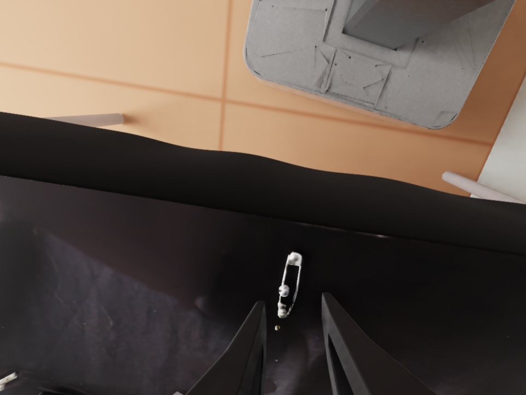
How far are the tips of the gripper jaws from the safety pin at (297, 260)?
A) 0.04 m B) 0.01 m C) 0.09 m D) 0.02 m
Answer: D)
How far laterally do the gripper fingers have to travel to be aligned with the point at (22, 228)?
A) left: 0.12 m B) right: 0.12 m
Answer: A)
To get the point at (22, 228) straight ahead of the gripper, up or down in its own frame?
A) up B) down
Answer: A)
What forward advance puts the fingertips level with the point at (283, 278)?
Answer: 0.01 m
